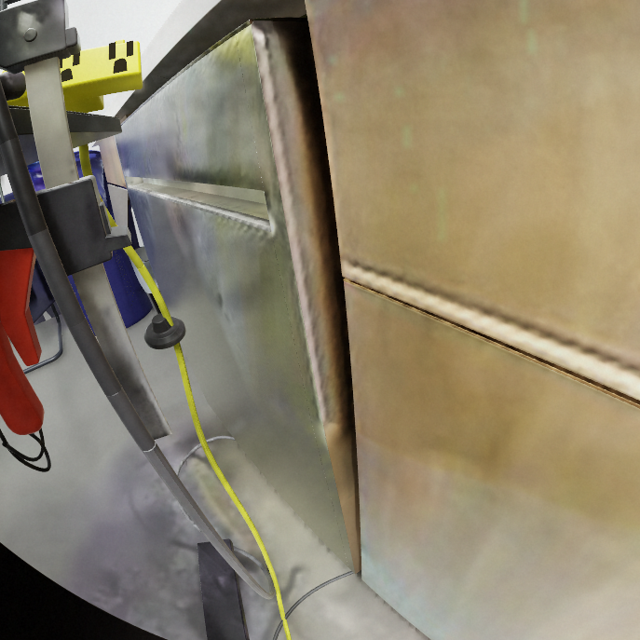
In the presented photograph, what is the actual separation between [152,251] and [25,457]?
0.426 meters

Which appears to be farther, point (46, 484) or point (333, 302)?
point (46, 484)

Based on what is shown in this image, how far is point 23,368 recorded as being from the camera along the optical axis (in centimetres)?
127.0

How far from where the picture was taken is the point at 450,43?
0.304 feet

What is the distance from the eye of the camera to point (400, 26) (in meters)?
0.102

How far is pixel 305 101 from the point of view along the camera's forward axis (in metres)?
0.163

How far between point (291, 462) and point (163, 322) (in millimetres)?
233

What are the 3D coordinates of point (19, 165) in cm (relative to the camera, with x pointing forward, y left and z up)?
(8.3, 10.3, 5.0)

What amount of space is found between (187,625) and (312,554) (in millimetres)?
300

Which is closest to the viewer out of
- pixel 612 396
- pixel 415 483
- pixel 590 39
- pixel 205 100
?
pixel 590 39

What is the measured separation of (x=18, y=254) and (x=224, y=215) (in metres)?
0.153

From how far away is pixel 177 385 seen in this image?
1.151 m

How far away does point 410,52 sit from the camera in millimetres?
106

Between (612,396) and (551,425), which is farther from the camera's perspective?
(551,425)

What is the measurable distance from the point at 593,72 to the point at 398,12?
0.078 metres

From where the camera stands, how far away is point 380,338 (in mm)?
205

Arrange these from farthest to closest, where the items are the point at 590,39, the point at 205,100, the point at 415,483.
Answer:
the point at 415,483, the point at 205,100, the point at 590,39

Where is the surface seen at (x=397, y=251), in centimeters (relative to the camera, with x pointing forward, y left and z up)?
(16.4, -3.7, 3.2)

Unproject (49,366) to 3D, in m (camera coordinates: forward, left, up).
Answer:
(1.279, 1.196, -0.249)

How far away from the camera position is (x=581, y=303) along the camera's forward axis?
0.102 metres

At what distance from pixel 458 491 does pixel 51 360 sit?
5.555ft

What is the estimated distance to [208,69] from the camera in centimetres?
17.6

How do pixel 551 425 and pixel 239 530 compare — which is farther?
pixel 239 530
